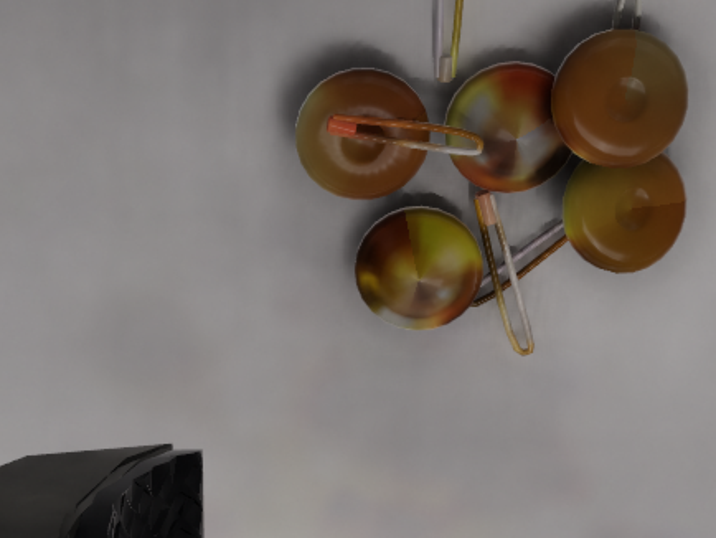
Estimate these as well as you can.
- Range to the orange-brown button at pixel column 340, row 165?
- 20.9 centimeters.
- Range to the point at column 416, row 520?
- 24.5 centimeters.
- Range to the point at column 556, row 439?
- 24.0 centimeters.
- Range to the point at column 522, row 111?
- 20.8 centimeters.
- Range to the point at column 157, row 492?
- 10.6 centimeters.
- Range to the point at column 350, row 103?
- 20.5 centimeters.
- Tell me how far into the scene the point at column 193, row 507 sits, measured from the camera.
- 11.2 centimeters.
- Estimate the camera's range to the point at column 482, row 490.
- 24.3 centimeters.
